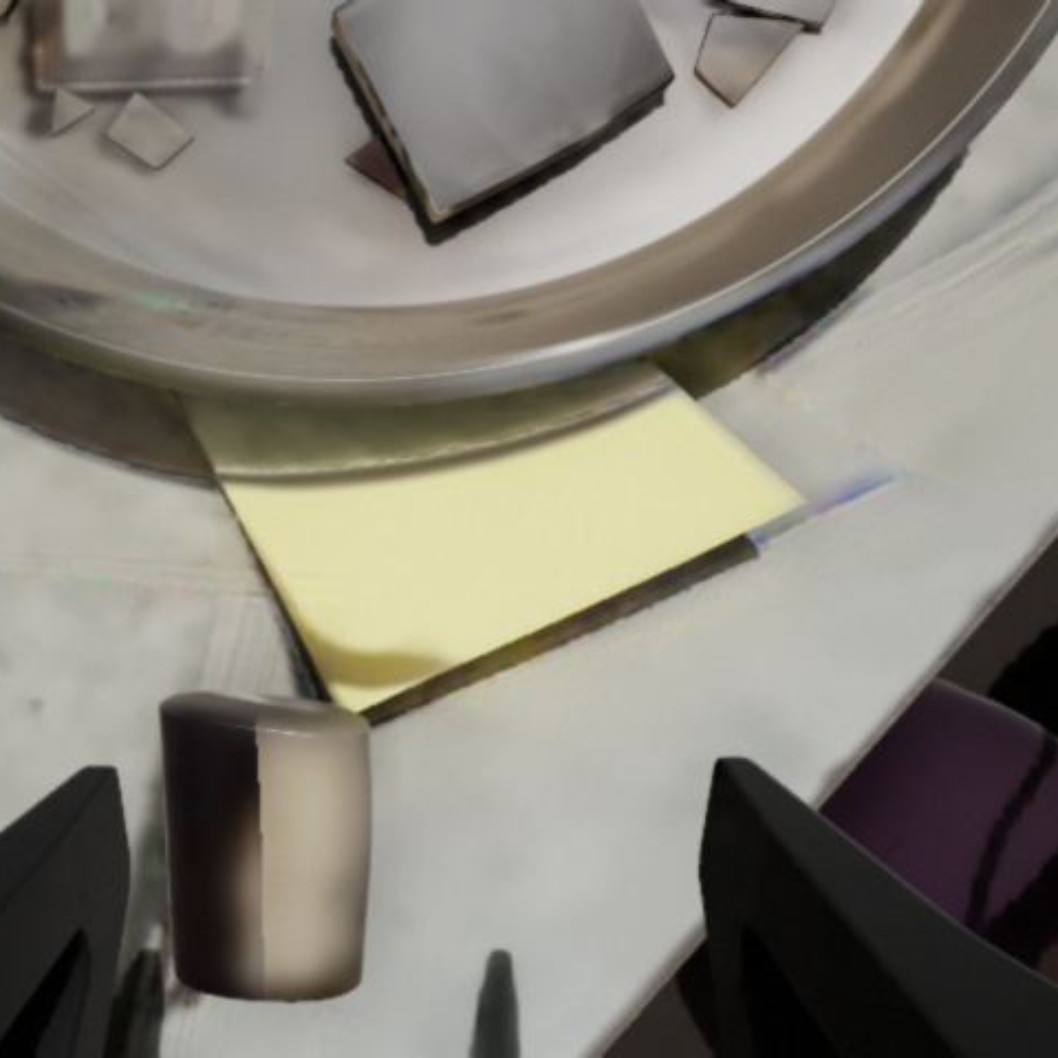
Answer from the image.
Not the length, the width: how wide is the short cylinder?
About 0.031 m.
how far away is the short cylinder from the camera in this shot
About 0.181 m.
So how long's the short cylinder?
About 0.045 m.
